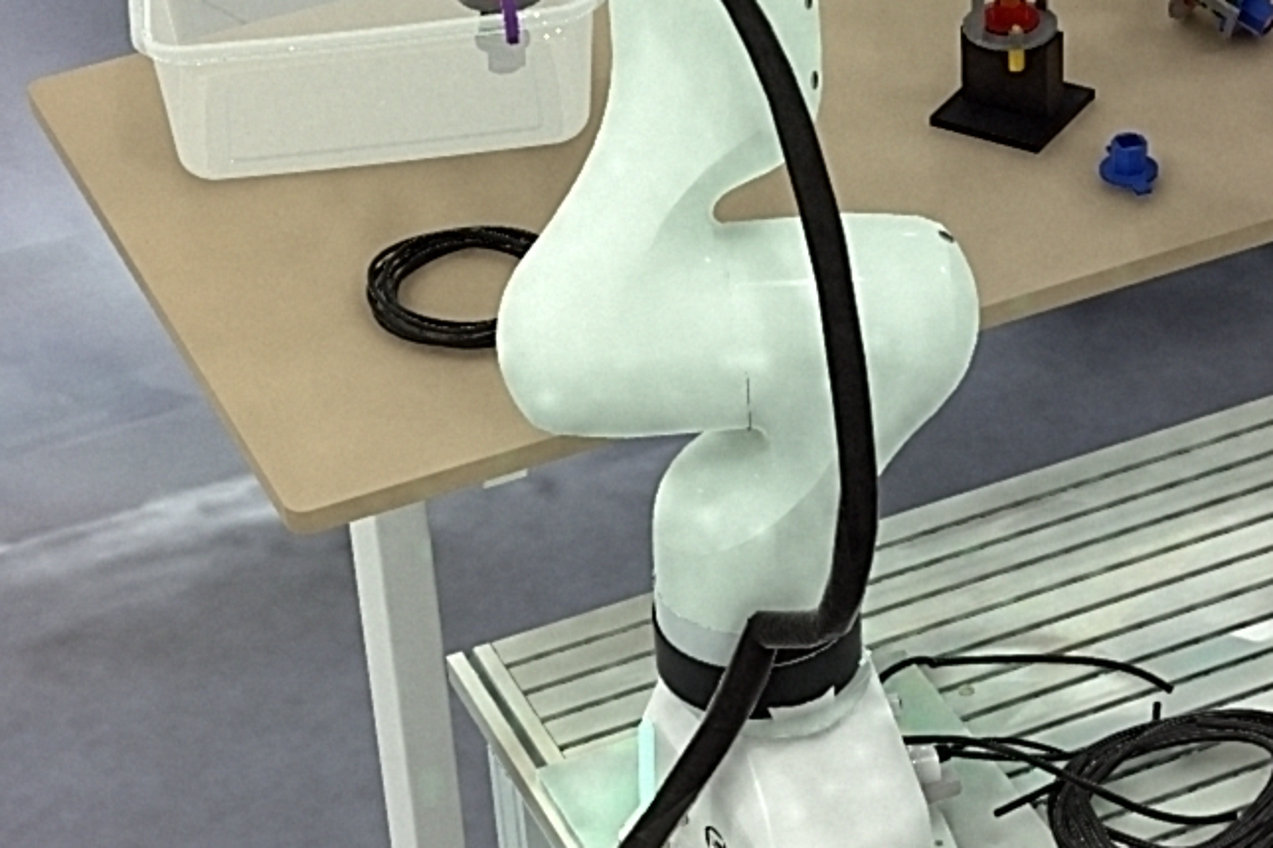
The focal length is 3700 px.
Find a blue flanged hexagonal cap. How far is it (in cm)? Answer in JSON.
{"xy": [1129, 163], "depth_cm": 245.1}
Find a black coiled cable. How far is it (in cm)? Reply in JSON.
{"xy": [431, 244], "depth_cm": 244.9}
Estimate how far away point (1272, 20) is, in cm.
261.3
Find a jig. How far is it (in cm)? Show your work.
Location: (1032, 99)
Edge pixels: (960, 69), (1088, 103)
Size in the image = √((1088 − 960)² + (103 − 69)²) = 132 px
True size ≈ 9.2 cm
Depth = focal length × true size / size in the image = 3700 × 9.2 / 132 = 257.9 cm
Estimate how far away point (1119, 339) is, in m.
3.84
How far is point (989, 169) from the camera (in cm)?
249.4
